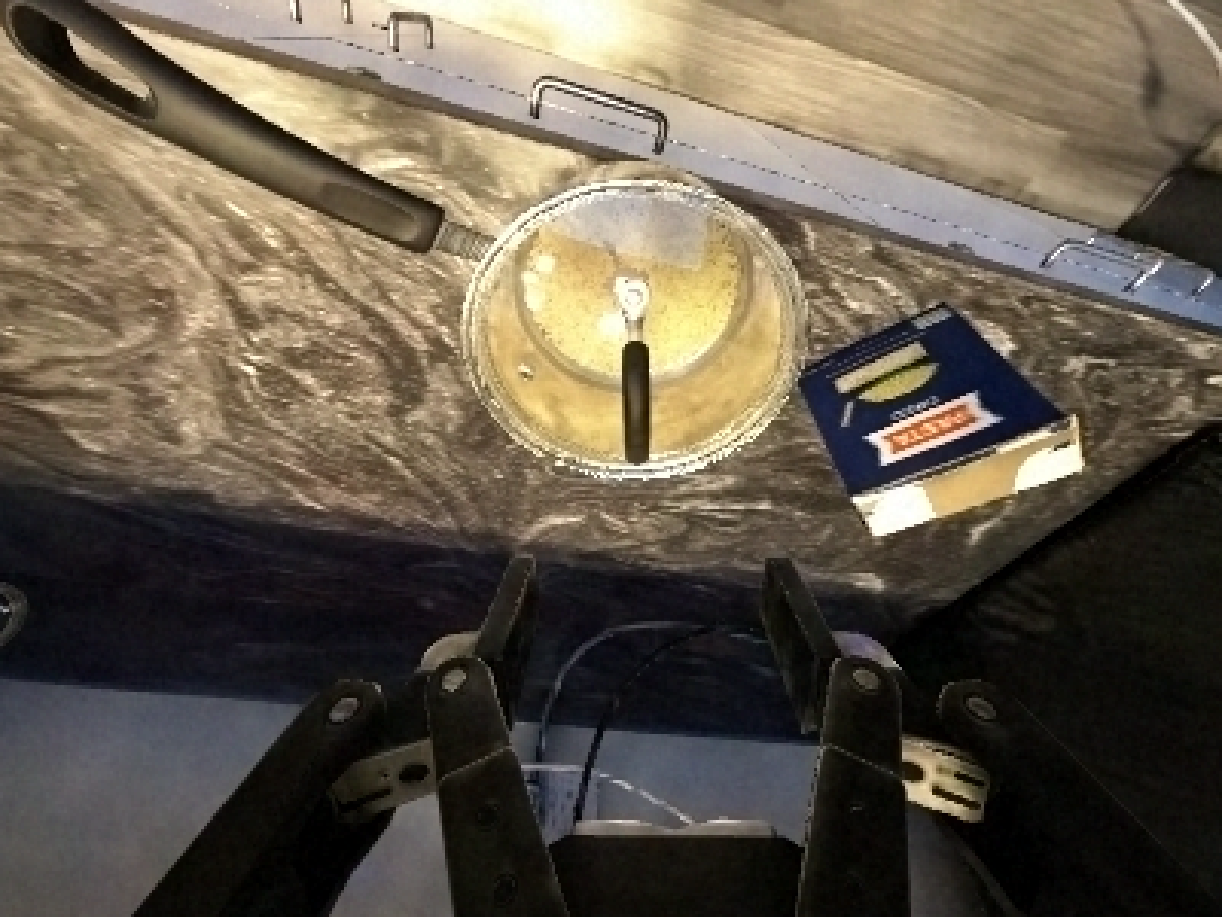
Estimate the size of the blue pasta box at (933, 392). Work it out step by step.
Physical span ≈ 13.4 cm
Opposite edges: (902, 323), (984, 503)
Apparent span = √((984 - 902)² + (503 - 323)²) = 198 px
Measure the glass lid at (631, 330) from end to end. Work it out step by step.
Physical span ≈ 16.1 cm
Opposite edges: (473, 330), (797, 330)
Apparent span = 797 - 473 = 324 px
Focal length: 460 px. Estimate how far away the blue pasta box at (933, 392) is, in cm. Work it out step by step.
Distance from the camera = focal length × physical span / apparent span = 460 × 13.4 / 198 = 31.1 cm
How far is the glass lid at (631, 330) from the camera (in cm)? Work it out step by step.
Distance from the camera = focal length × physical span / apparent span = 460 × 16.1 / 324 = 22.9 cm
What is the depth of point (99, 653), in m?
0.51
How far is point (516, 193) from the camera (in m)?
0.28
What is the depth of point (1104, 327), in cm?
34.1
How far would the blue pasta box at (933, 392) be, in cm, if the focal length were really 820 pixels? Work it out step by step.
Distance from the camera = focal length × physical span / apparent span = 820 × 13.4 / 198 = 55.5 cm
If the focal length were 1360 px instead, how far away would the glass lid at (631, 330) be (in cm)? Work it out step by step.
Distance from the camera = focal length × physical span / apparent span = 1360 × 16.1 / 324 = 67.6 cm
